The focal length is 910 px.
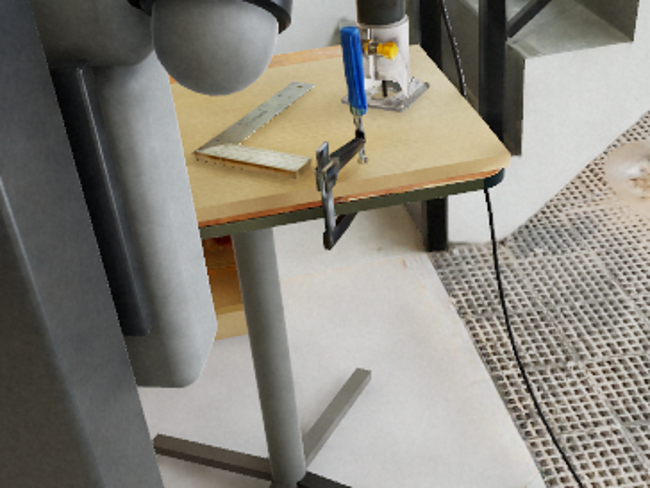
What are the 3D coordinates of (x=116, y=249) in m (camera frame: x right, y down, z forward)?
(-0.153, 0.004, 0.667)

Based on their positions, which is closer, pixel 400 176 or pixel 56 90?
pixel 56 90

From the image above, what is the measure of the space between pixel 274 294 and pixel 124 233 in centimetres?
76.5

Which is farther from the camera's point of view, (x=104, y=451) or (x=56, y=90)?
(x=104, y=451)

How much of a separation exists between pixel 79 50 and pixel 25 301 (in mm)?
175

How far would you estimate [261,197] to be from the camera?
1.069 m

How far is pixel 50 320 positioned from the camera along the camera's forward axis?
56.4 cm

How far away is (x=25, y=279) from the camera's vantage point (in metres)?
0.541

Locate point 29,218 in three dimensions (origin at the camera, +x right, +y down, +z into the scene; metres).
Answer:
(-0.175, -0.014, 0.540)

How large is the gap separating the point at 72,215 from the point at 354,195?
531mm

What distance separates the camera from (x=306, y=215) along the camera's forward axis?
107.4cm

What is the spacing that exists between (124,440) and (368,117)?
2.191ft

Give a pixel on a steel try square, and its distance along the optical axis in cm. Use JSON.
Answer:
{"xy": [295, 168], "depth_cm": 109.2}

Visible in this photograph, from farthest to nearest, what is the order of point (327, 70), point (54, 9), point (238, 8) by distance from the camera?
point (327, 70) → point (54, 9) → point (238, 8)

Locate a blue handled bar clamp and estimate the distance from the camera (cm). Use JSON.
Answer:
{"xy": [336, 159], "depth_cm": 104.4}

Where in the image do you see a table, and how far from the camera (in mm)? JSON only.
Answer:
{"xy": [263, 345], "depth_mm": 1464}

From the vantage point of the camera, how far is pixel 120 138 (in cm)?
63.7

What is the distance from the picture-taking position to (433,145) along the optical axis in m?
1.142

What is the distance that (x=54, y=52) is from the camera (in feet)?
2.024

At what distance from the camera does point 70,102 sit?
23.89 inches
